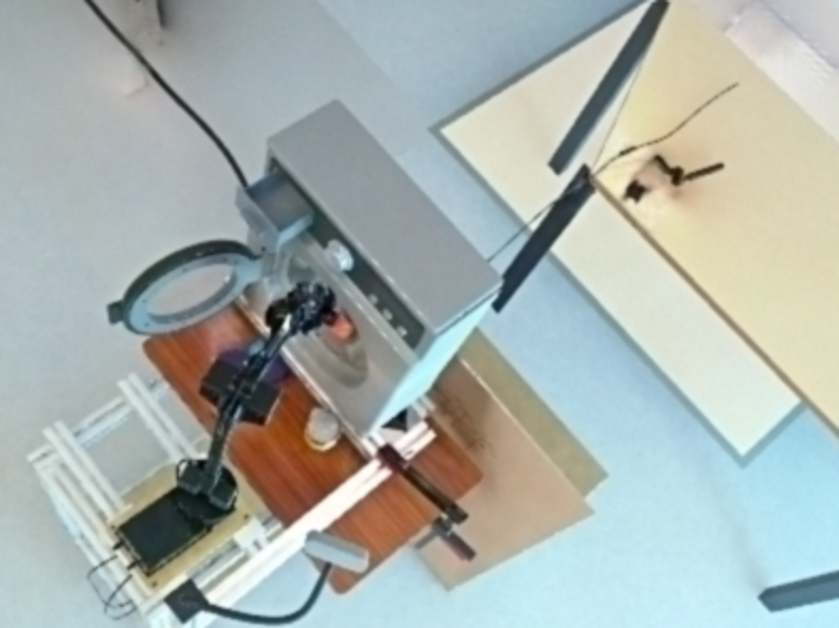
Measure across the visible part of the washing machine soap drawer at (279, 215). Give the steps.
Physical span ≈ 10.1 cm
Edges: (251, 183), (295, 234)
Span in pixels = √((295 − 251)² + (234 − 183)²) = 67 px
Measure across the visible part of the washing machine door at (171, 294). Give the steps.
Physical span ≈ 26.9 cm
Edges: (111, 325), (255, 253)
Span in pixels = √((255 − 111)² + (325 − 253)²) = 161 px
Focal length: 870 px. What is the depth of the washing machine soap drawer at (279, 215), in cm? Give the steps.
Distance = focal length × physical span ÷ span in pixels = 870 × 10.1 ÷ 67 = 131.1 cm
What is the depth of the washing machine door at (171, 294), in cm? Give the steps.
Distance = focal length × physical span ÷ span in pixels = 870 × 26.9 ÷ 161 = 145.4 cm
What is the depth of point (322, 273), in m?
1.348
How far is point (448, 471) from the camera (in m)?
1.666
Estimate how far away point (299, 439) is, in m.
1.640
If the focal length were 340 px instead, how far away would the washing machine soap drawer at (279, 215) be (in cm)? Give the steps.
Distance = focal length × physical span ÷ span in pixels = 340 × 10.1 ÷ 67 = 51.3 cm
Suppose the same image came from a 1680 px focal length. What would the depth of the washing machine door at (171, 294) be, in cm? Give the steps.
Distance = focal length × physical span ÷ span in pixels = 1680 × 26.9 ÷ 161 = 280.7 cm
